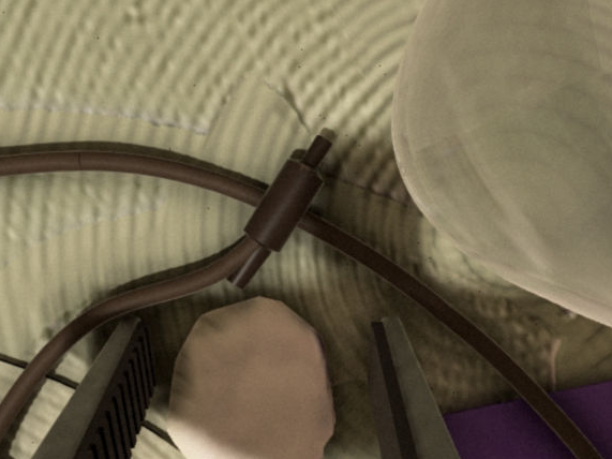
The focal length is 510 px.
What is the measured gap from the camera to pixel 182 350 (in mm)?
144

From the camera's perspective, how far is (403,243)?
0.148m

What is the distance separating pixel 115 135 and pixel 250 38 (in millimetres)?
47

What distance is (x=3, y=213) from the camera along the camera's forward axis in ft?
0.475

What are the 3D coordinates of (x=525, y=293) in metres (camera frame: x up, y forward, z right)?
(-0.018, 0.149, 0.063)

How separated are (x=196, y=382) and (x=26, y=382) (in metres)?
0.044

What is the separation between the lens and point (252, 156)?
0.146m

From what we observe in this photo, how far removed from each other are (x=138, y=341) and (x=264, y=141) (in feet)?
0.209

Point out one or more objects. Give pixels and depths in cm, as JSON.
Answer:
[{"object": "dark brown cable", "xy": [281, 195], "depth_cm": 13.3}, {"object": "white fabric circle", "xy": [271, 386], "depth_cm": 14.1}]

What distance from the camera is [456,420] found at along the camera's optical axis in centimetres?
14.7

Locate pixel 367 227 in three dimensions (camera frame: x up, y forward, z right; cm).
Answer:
(0.0, 14.7, 1.7)

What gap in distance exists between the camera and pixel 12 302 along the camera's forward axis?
0.146 m

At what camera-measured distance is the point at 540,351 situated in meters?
0.150

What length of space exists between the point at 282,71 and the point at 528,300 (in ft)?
0.317

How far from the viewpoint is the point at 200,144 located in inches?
5.71
